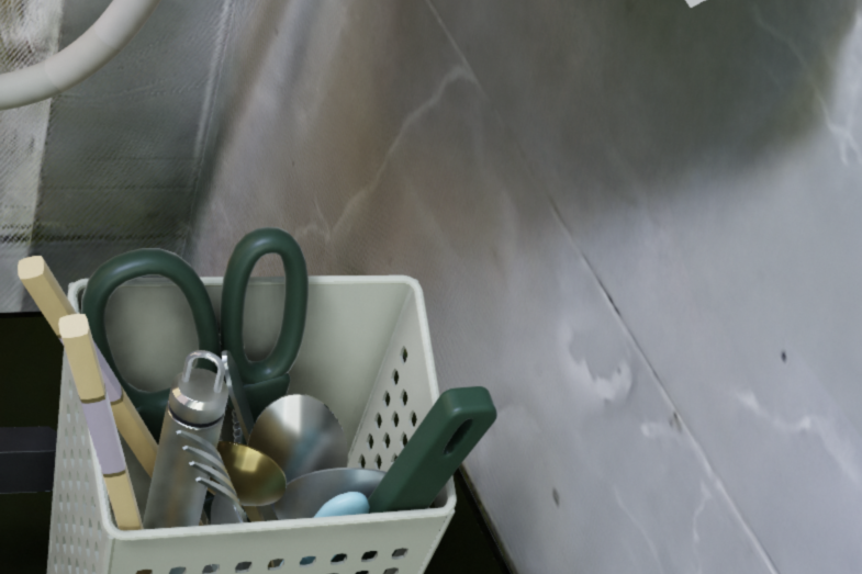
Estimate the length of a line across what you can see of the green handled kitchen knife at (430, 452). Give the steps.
Real size ≈ 1.9 cm
Edges: (410, 437), (455, 471)
Size in the image = sqrt((455 - 410)^2 + (471 - 437)^2) = 56 px
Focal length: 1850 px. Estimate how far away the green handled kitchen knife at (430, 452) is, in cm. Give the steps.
Depth = focal length * real size / size in the image = 1850 * 1.9 / 56 = 62.8 cm
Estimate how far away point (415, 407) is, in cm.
61.8
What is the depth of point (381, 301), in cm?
61.9
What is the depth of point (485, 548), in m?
0.779
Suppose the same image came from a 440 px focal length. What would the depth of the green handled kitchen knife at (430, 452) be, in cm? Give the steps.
Depth = focal length * real size / size in the image = 440 * 1.9 / 56 = 14.9 cm
